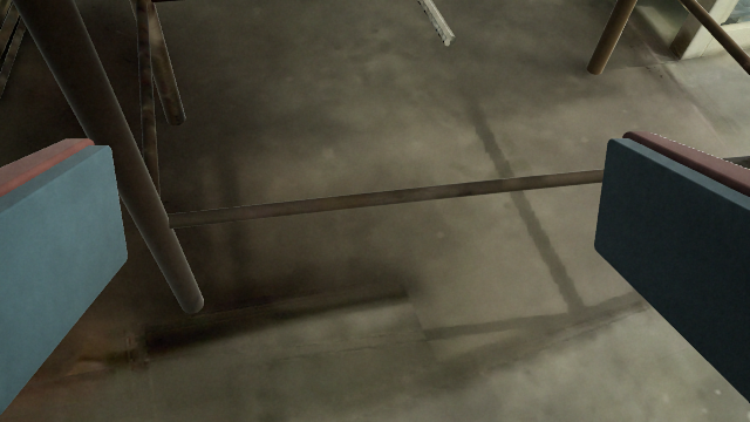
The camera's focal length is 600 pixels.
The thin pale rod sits 11.8 cm from the gripper's fingertips.
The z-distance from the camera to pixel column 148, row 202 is 48.8 cm.
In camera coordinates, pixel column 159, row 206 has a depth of 51.1 cm.
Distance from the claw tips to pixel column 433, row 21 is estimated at 12.0 cm.
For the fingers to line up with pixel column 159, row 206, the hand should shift 16.1 cm to the left.
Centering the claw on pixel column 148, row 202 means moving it 16.3 cm to the left and 12.7 cm down.
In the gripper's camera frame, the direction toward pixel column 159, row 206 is down.
